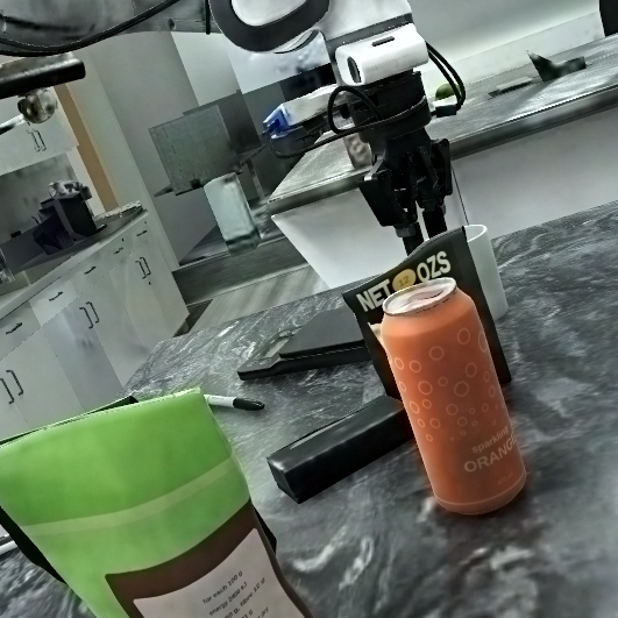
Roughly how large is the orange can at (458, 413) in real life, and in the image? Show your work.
Real span ≈ 16.1 cm
Opposite edges: (416, 285), (491, 510)
Span in pixels = √((491 - 416)² + (510 - 285)²) = 237 px
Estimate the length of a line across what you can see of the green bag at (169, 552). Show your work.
Real span ≈ 10.0 cm
Opposite edges: (80, 597), (254, 510)
Span in pixels = √((254 - 80)² + (597 - 510)²) = 195 px
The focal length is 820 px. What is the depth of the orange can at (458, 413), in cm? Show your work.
Depth = focal length · real span / span in pixels = 820 · 16.1 / 237 = 55.7 cm
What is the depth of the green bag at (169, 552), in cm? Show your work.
Depth = focal length · real span / span in pixels = 820 · 10.0 / 195 = 42.1 cm
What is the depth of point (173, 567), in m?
0.410
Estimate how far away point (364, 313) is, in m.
0.717
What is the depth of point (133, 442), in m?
0.400
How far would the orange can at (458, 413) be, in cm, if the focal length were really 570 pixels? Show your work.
Depth = focal length · real span / span in pixels = 570 · 16.1 / 237 = 38.7 cm
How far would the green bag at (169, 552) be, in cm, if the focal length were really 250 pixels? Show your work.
Depth = focal length · real span / span in pixels = 250 · 10.0 / 195 = 12.8 cm
